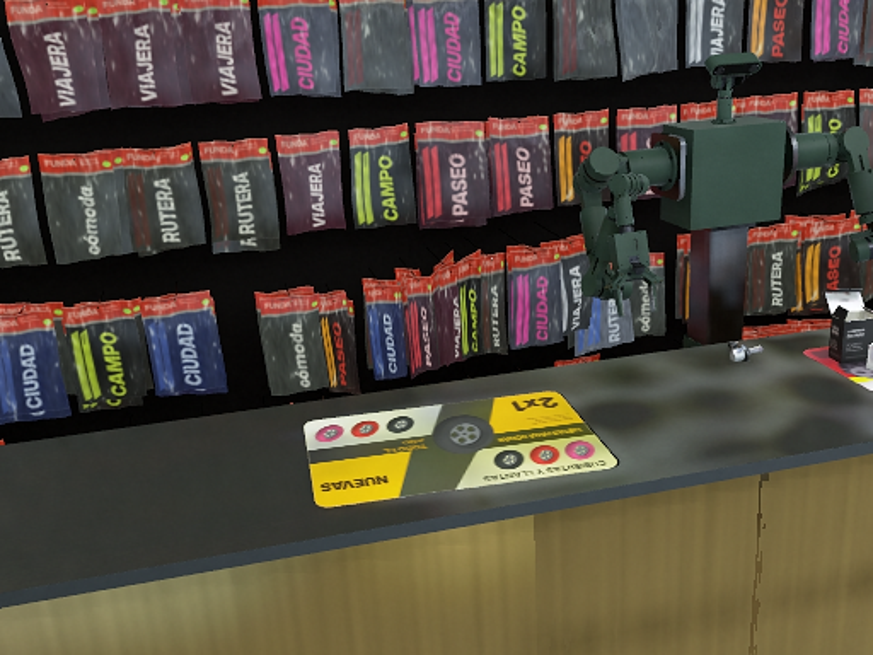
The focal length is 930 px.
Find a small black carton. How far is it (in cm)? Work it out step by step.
Location: (851, 321)
Opposite edges: (848, 290), (852, 362)
Apparent size = √((852 − 848)² + (362 − 290)²) = 72 px
True size ≈ 18.2 cm
Depth = focal length × true size / apparent size = 930 × 18.2 / 72 = 235.1 cm
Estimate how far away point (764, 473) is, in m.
1.882
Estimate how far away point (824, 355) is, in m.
2.310
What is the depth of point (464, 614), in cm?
181.4
